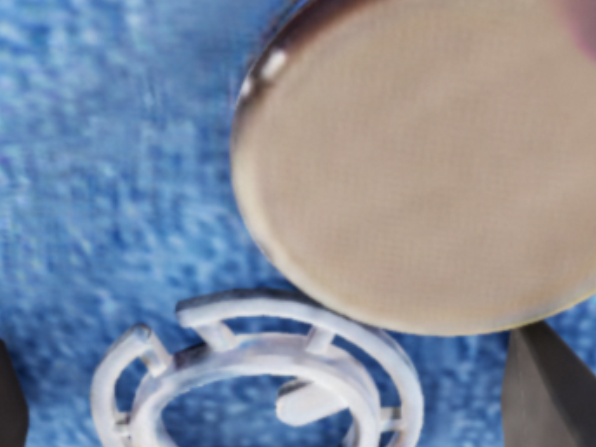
camera-to-point at (556, 272) distance ... 8.0 centimetres
viewer distance to the point at (343, 348) ... 9.4 centimetres
depth at the point at (570, 280) ... 8.0 centimetres
depth offset the point at (468, 400) relative to the point at (430, 68) ... 3.3 centimetres
point-to-point distance the point at (570, 280)–the point at (430, 68) ... 2.7 centimetres
real distance the point at (216, 233) to the point at (556, 272) ... 3.3 centimetres
